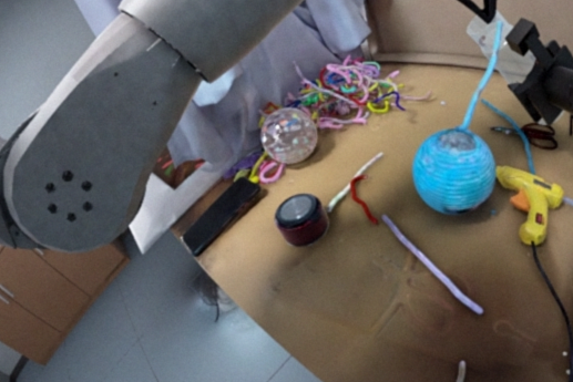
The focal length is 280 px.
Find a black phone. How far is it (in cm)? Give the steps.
Location: (225, 208)
Edges: (187, 248), (253, 182)
Span in the image = sqrt((253 - 187)^2 + (248 - 182)^2) = 93 px
Real span: about 16.9 cm
Distance from the camera = focal length * real span / span in the image = 280 * 16.9 / 93 = 50.9 cm
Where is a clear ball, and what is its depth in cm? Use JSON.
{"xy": [288, 134], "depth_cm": 46.2}
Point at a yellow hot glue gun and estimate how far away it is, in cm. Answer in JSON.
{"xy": [541, 197], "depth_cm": 26.3}
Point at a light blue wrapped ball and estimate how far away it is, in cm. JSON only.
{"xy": [450, 155], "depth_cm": 26.5}
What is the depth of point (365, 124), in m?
0.546
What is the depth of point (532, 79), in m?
0.258
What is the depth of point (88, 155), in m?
0.135
